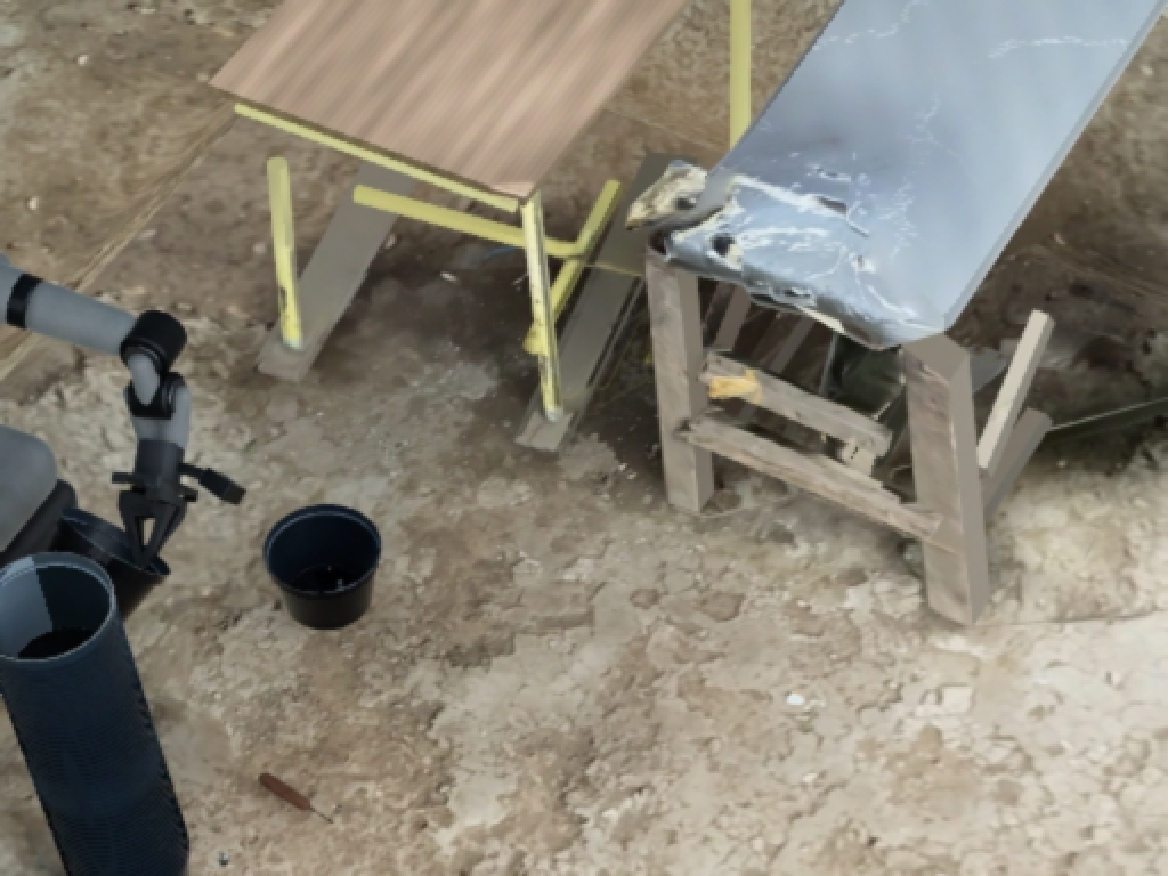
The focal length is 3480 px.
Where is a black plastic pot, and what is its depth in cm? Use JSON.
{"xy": [341, 546], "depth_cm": 434.9}
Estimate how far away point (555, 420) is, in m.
4.50
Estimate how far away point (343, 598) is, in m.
4.24
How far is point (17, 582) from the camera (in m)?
3.67
